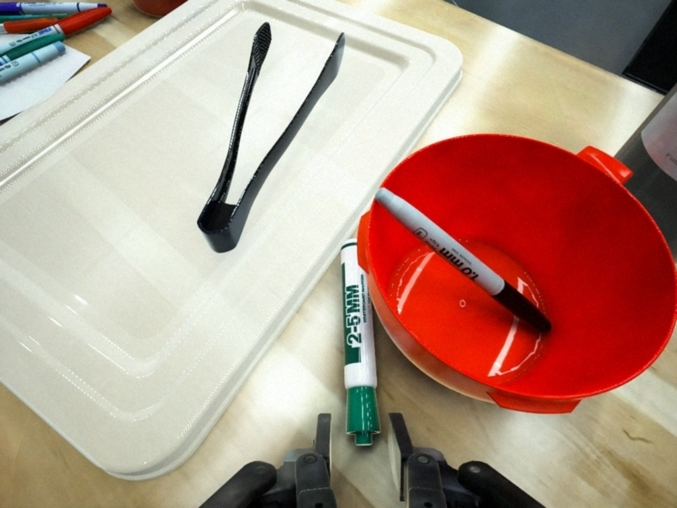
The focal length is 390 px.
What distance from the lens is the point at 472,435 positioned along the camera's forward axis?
0.211 meters

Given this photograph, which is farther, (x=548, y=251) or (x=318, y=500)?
(x=548, y=251)

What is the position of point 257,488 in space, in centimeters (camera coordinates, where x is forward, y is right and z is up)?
(13.7, -2.8, -8.2)

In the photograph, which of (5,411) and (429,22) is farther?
(429,22)

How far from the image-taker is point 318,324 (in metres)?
0.241

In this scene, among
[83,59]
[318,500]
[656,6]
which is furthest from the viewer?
[656,6]

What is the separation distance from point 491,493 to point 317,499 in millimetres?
60

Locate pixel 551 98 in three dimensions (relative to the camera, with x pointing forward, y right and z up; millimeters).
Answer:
(345, 188, 138)

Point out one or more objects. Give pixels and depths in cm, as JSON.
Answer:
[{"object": "black utensil", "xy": [221, 217], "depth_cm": 25.3}, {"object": "green capped marker", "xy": [356, 327], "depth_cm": 22.2}, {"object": "grey marker", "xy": [458, 258], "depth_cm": 19.8}]

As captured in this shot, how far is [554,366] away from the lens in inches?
8.23

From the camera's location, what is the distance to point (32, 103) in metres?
0.336

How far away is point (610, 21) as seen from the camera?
106.2 cm

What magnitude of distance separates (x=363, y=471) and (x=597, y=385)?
0.118m

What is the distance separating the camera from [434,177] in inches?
8.99

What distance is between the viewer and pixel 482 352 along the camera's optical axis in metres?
0.227

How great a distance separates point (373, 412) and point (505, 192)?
150 mm

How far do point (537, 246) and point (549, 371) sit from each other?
0.077 metres

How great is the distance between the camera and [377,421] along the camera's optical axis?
20.1cm
